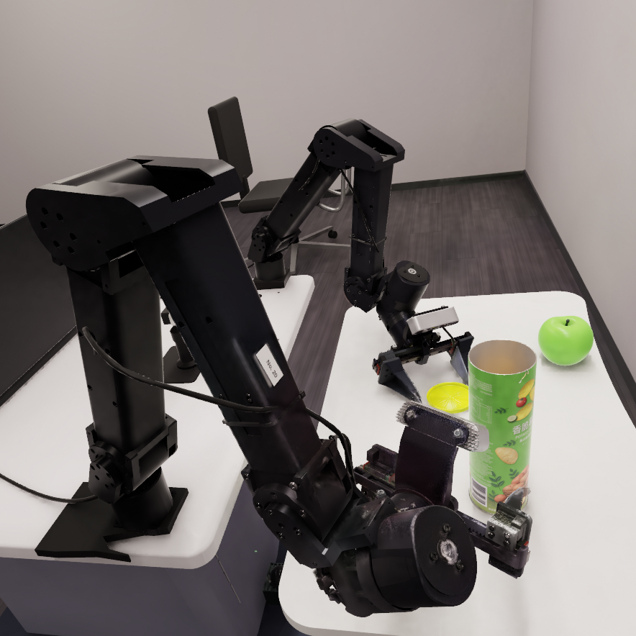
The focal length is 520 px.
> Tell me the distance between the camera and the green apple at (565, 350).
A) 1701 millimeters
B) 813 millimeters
B)
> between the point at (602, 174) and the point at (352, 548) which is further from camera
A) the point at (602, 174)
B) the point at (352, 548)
A)
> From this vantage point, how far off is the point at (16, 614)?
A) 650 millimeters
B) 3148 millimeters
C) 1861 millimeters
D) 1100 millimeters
D)
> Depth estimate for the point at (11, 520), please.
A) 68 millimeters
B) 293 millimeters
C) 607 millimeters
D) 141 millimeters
C)
